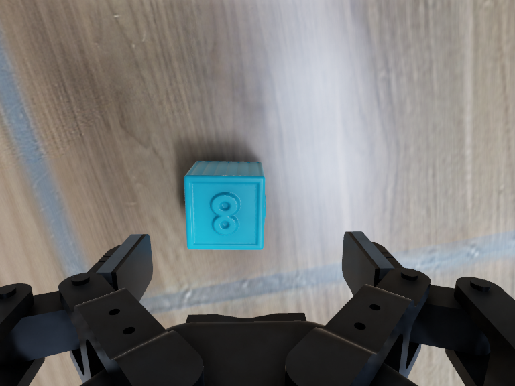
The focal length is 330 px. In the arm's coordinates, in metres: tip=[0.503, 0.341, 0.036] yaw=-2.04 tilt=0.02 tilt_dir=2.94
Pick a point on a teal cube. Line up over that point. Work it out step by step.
Teal cube: pixel (222, 192)
Where the gripper would land: (247, 198)
Offset right in the picture ≈ -0.017 m
Offset up in the picture ≈ 0.005 m
Picture right, in the arm's axes = (cos(yaw), sin(yaw)) = (cos(-2.04), sin(-2.04)) = (-0.452, -0.892)
Picture up, in the arm's axes = (-sin(yaw), cos(yaw)) = (0.892, -0.452)
Move = offset right · picture right + offset up · picture up = -0.017 · (-0.452, -0.892) + 0.005 · (0.892, -0.452) = (0.012, 0.013) m
New position = tip + move = (0.503, 0.341) + (0.012, 0.013) = (0.515, 0.354) m
Distance to move = √(0.012² + 0.013²) = 0.018 m
Lined up to begin with (within 0.02 m)? 0.018 < 0.02, so yes
